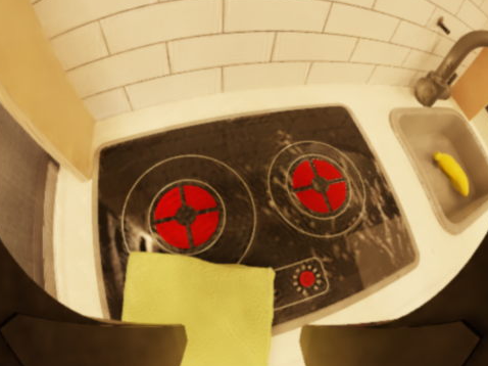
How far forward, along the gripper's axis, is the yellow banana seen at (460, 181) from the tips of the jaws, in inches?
7.7

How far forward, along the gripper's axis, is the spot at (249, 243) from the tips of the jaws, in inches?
3.0

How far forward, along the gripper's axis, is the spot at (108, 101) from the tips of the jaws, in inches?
5.0

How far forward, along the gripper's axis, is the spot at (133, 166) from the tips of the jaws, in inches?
4.2

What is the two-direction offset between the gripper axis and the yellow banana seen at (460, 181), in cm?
37.1 right, 4.8 up

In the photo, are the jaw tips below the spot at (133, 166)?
Yes.

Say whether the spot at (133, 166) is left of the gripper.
Yes.

